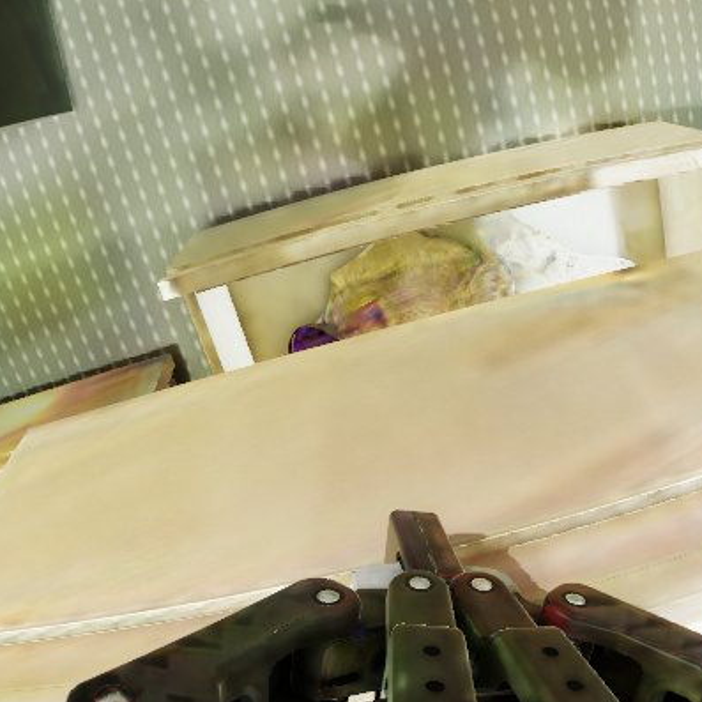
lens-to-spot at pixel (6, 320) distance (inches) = 34
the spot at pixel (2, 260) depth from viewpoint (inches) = 32
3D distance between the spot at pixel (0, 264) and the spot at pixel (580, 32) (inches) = 33
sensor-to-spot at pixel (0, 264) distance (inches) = 32
